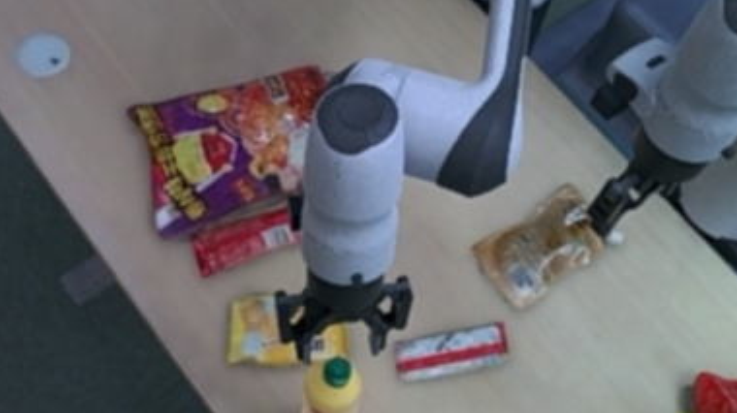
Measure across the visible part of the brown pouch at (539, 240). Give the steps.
Physical span ≈ 9.2 cm
Opposite edges: (525, 219), (562, 274)
Span in the image = √((562 - 525)² + (274 - 219)²) = 66 px
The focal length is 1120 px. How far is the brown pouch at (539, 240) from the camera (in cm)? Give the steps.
Distance from the camera = focal length × physical span / span in the image = 1120 × 9.2 / 66 = 156.1 cm
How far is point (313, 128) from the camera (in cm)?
93.5
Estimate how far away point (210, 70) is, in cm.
162.7
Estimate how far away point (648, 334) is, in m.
1.492
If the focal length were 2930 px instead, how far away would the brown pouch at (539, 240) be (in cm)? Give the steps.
Distance from the camera = focal length × physical span / span in the image = 2930 × 9.2 / 66 = 408.4 cm
